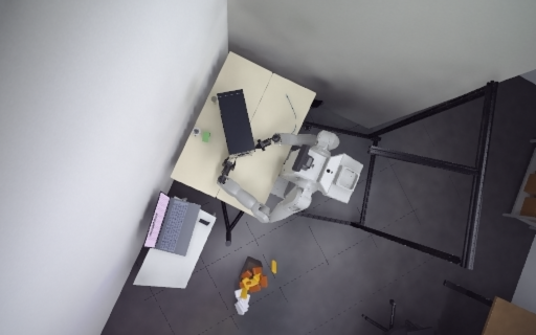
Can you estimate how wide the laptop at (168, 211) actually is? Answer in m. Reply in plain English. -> The real-world width of the laptop at (168, 211) is close to 0.37 metres.
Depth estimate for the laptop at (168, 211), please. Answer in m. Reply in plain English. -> The range from the camera to the laptop at (168, 211) is 2.56 metres.
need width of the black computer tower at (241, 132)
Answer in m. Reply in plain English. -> The estimated width of the black computer tower at (241, 132) is 0.18 metres.
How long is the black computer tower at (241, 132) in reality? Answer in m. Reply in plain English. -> In the real world, the longest dimension of the black computer tower at (241, 132) is about 0.49 metres.
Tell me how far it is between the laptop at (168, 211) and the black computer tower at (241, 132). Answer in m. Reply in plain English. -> Going straight from the laptop at (168, 211) to the black computer tower at (241, 132) covers 1.04 metres.
